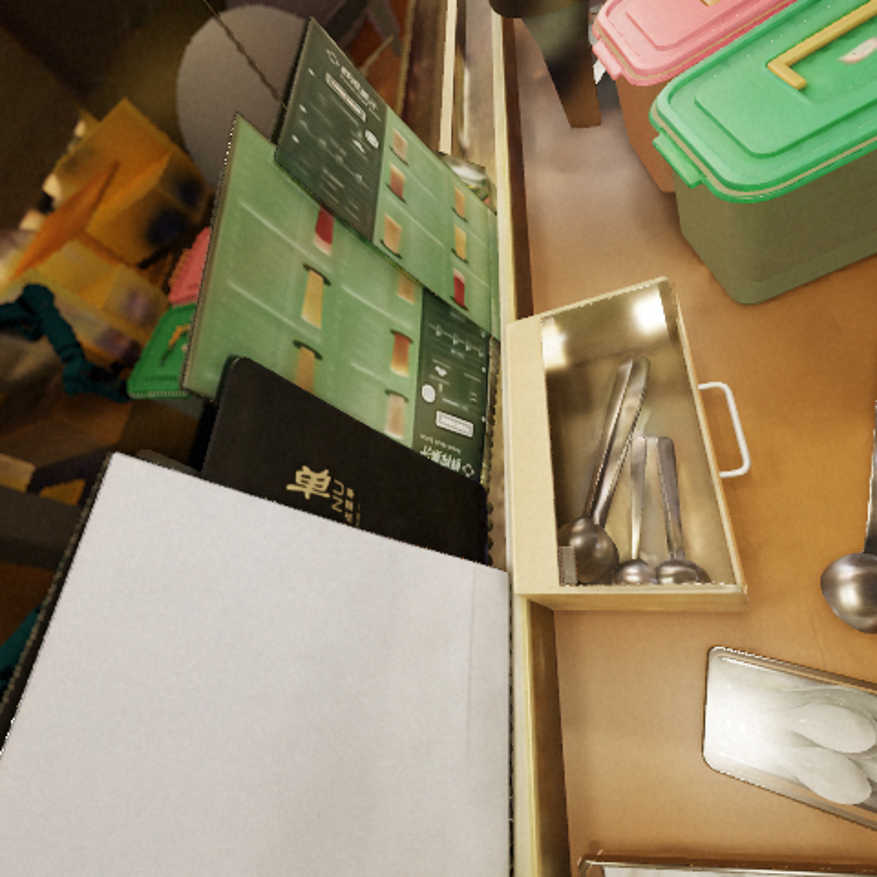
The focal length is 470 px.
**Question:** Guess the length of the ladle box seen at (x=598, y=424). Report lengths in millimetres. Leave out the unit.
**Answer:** 377

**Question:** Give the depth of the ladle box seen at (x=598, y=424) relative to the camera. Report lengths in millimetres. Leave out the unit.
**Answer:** 527

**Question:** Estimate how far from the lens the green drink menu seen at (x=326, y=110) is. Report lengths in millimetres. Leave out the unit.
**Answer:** 580

